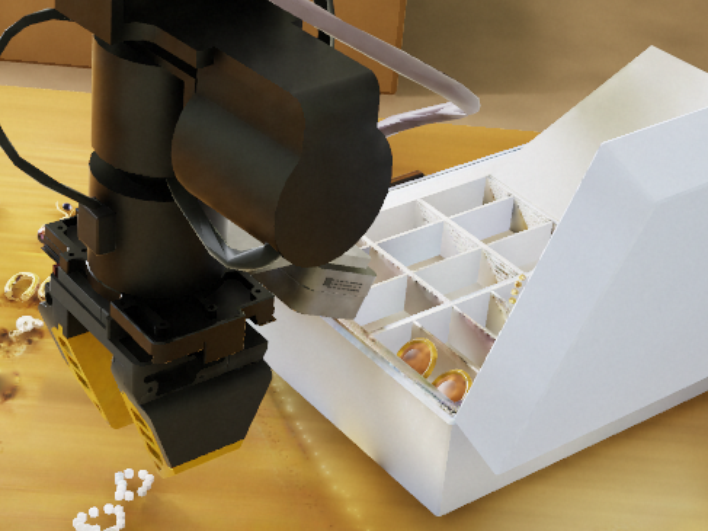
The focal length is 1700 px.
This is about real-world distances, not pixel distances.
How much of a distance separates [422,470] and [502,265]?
13.3cm

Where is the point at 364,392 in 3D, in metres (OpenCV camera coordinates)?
(0.005, 0.058, 0.785)

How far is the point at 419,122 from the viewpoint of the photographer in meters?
0.706

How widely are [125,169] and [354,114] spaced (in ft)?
0.352

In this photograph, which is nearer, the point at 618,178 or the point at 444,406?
the point at 618,178

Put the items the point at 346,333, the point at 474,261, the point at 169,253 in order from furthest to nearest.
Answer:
1. the point at 474,261
2. the point at 346,333
3. the point at 169,253

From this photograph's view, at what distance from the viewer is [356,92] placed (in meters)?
0.583

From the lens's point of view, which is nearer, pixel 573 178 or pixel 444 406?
pixel 444 406

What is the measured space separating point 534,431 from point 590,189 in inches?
5.01

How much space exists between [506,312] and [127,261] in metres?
0.225

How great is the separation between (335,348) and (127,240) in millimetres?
162

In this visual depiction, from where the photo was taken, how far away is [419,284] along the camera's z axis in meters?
0.828

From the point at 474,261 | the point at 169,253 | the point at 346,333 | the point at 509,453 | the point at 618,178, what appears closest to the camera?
the point at 618,178

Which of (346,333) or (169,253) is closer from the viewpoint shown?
(169,253)

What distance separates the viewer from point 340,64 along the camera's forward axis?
591mm

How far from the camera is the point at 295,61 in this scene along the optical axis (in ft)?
1.935

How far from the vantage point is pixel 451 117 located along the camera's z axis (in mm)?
683

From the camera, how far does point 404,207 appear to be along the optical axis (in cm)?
89.0

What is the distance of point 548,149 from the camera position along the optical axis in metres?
0.930

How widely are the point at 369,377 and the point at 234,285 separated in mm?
108

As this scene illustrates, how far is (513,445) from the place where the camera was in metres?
0.704

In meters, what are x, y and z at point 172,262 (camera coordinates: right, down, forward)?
(-0.071, -0.001, 0.667)

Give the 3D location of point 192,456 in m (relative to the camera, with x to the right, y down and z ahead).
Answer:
(-0.066, 0.078, 0.703)
